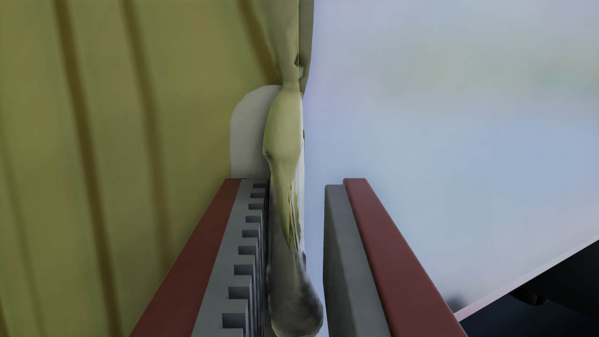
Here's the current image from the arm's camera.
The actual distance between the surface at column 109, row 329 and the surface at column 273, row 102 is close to 2.3 inches.
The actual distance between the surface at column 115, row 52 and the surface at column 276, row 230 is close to 1.5 inches.
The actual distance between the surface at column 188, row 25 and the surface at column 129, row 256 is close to 1.7 inches.
